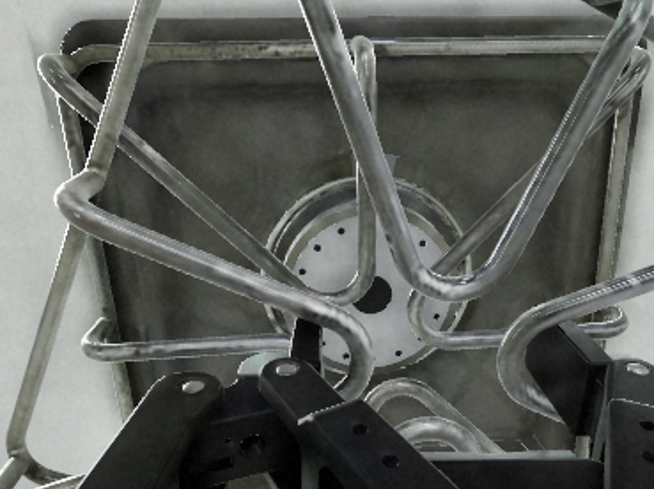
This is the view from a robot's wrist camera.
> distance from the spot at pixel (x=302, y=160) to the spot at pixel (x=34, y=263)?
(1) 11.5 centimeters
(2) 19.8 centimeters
1
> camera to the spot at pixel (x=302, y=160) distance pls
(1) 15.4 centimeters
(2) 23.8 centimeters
2
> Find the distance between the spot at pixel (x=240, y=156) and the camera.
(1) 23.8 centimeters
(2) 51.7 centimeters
1
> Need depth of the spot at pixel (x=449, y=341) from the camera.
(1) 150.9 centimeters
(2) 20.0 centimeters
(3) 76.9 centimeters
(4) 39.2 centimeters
2
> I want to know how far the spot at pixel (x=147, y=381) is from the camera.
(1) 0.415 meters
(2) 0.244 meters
2
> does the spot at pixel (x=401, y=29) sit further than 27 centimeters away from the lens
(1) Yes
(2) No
2
